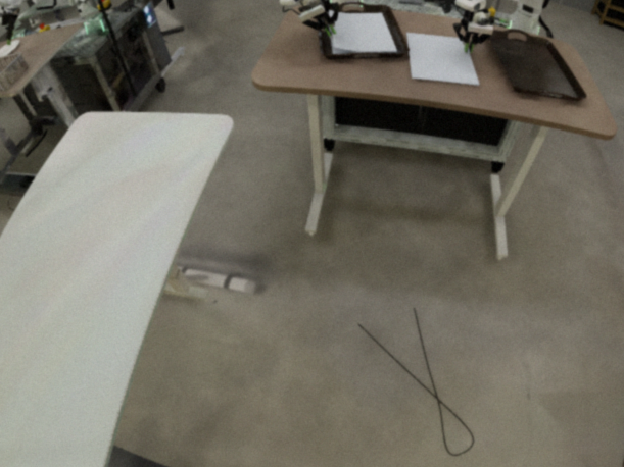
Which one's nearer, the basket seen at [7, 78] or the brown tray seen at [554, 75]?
the brown tray
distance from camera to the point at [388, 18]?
approx. 4.2 ft
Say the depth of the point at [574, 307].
approx. 5.1 ft
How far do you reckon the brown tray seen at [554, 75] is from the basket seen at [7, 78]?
approx. 7.5 ft
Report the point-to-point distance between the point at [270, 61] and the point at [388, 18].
approx. 1.7 ft
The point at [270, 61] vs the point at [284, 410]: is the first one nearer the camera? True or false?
true
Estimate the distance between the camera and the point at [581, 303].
approx. 5.1 ft
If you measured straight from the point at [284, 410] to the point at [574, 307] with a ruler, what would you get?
approx. 4.6 ft
